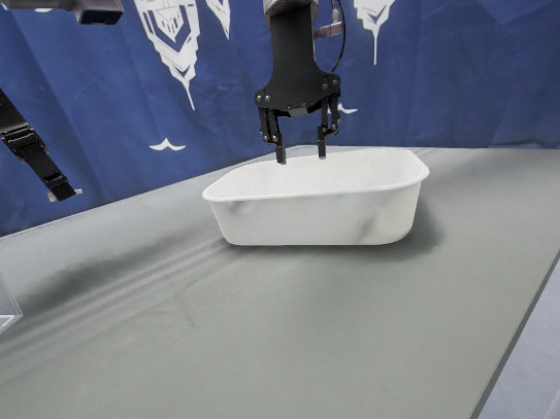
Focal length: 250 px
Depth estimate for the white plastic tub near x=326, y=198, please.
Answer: about 234 mm
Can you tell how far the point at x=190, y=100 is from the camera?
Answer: about 639 mm
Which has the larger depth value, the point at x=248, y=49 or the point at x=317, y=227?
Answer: the point at x=248, y=49
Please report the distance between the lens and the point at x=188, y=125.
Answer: about 653 mm
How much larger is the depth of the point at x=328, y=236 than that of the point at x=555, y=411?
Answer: about 118 mm
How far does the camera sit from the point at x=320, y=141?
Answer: about 267 mm
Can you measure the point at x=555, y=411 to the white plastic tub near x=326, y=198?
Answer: about 185 mm
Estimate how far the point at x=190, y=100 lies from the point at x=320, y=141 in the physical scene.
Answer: about 504 mm
